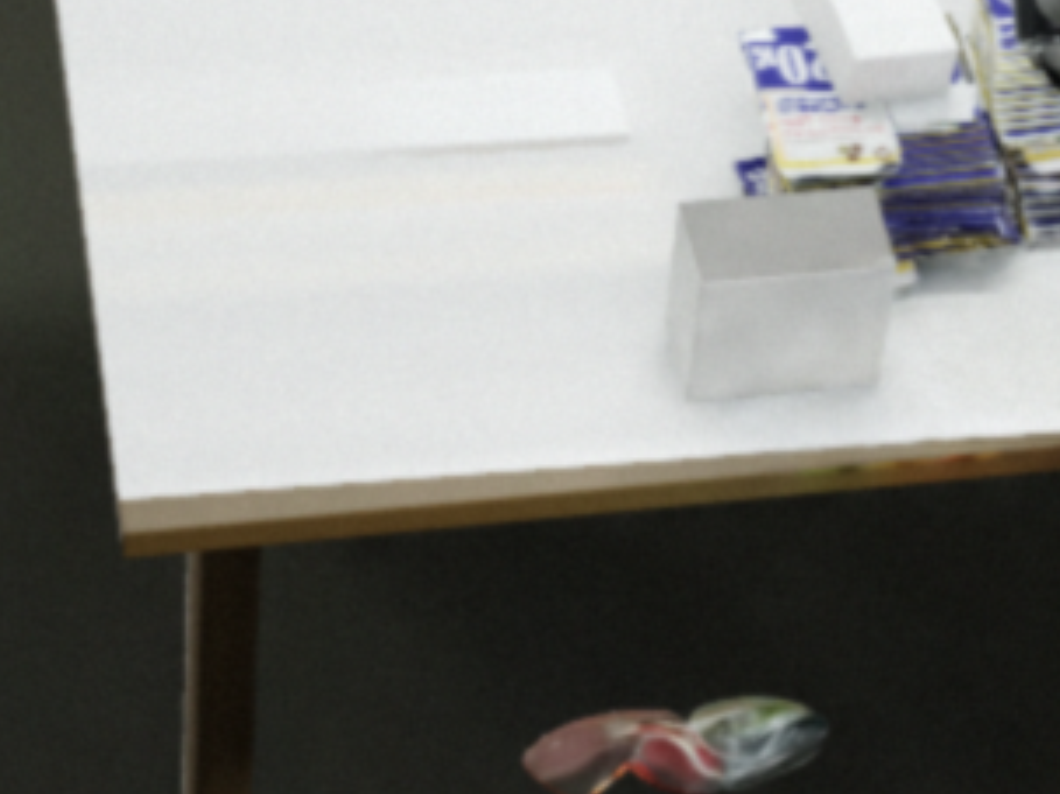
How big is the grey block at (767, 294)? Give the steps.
Physical size ≈ 18.2 cm
Edge pixels: (664, 304), (894, 283)
Size in pixels = √((894 − 664)² + (304 − 283)²) = 231 px
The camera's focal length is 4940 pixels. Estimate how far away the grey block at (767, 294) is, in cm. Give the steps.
Depth = focal length × physical size / size in pixels = 4940 × 18.2 / 231 = 389.2 cm
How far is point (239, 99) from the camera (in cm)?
388.4
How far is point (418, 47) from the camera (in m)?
3.946
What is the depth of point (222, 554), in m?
3.860
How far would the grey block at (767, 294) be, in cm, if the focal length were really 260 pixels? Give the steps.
Depth = focal length × physical size / size in pixels = 260 × 18.2 / 231 = 20.5 cm
